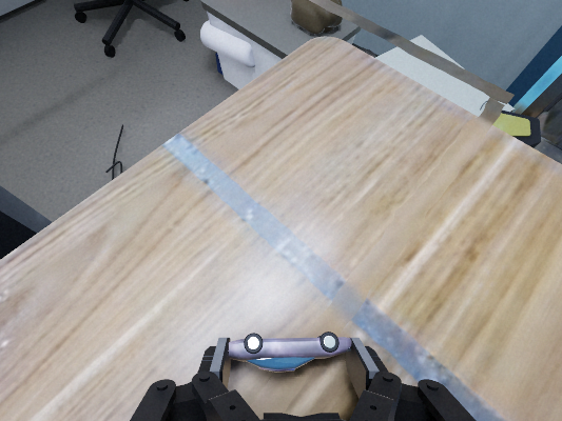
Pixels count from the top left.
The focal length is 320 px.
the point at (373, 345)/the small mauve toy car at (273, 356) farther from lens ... The point at (373, 345)
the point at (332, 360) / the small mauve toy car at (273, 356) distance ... 4.7 cm
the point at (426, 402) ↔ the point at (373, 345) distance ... 6.7 cm
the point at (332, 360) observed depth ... 20.2 cm
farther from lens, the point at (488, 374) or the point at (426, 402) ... The point at (488, 374)
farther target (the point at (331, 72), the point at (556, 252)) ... The point at (331, 72)
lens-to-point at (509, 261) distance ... 23.9 cm
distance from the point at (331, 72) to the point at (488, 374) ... 28.2 cm
